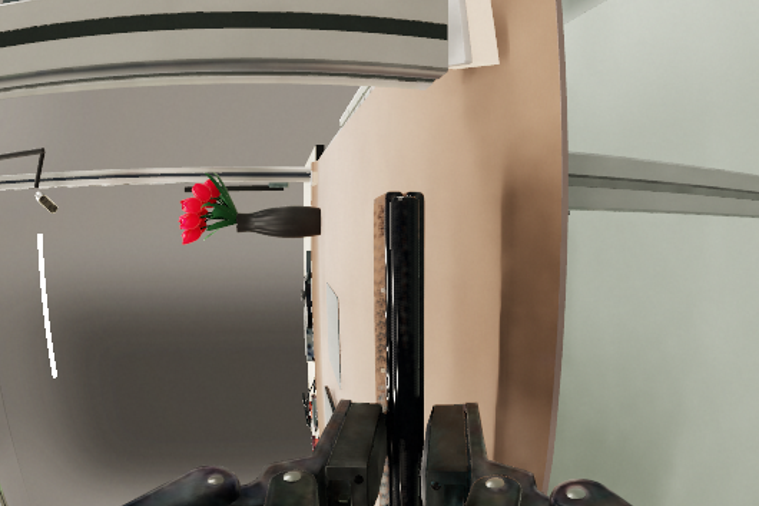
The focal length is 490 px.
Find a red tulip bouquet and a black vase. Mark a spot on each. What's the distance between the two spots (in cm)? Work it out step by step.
Red tulip bouquet: at (194, 222), depth ≈ 101.0 cm
Black vase: at (289, 227), depth ≈ 110.4 cm
Gap across the image ≈ 20.1 cm
Depth gap = 110.4 - 101.0 = 9.4 cm
Distance = sqrt(gap across the image^2 + depth gap^2) = sqrt(20.1^2 + 9.4^2) = 22.2 cm
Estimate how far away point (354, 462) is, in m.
0.123
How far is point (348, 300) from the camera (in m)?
0.692
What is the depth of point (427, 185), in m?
0.312
